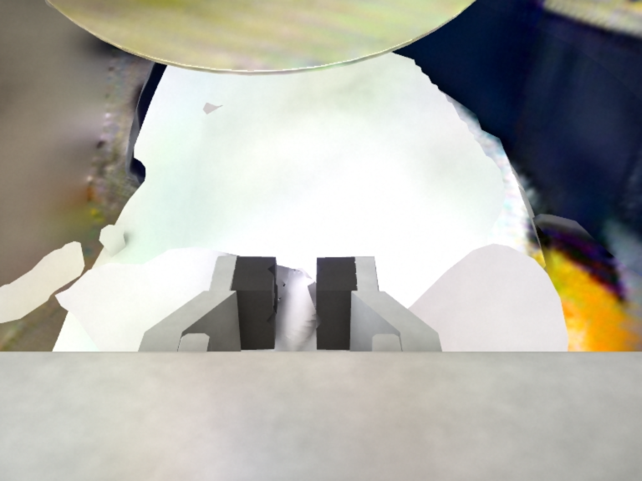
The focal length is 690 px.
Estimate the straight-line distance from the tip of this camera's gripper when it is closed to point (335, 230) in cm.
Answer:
18.5

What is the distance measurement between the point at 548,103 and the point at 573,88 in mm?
15

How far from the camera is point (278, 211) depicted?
1.214 feet

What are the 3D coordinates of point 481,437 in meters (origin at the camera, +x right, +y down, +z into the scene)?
(0.025, 0.031, 0.109)

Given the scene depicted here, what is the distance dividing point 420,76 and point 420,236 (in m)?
0.122

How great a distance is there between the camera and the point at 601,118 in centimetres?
38.0

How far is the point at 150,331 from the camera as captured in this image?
0.144m

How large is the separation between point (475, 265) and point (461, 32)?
234 mm

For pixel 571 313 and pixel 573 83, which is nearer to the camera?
pixel 571 313

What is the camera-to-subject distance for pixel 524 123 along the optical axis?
1.325 ft

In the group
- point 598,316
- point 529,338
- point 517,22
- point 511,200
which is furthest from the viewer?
point 517,22

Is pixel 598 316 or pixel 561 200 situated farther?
pixel 561 200

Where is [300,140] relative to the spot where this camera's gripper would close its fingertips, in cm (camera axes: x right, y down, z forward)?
(-0.6, -6.7, 22.1)

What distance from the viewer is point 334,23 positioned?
6.00 inches

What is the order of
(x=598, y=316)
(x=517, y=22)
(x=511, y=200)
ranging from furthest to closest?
(x=517, y=22), (x=511, y=200), (x=598, y=316)

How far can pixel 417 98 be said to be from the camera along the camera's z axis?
41.8 centimetres

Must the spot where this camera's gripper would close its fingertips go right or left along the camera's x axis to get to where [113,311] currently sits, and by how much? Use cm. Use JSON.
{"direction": "left", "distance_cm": 5.7}

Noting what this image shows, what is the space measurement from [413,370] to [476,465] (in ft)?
0.071

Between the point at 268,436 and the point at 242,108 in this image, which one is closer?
the point at 268,436

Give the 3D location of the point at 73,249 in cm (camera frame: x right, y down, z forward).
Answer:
(-12.2, 0.4, 34.1)

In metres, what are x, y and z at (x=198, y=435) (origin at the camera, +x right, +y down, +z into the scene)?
(-0.019, 0.031, 0.110)

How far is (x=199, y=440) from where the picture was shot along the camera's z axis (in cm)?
10.9

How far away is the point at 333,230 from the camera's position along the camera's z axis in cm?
36.3

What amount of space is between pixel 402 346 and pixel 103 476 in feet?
0.205

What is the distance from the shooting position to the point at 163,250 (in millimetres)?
357

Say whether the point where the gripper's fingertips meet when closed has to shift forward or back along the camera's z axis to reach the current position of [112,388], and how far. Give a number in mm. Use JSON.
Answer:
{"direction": "back", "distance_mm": 61}

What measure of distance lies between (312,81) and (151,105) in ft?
0.325
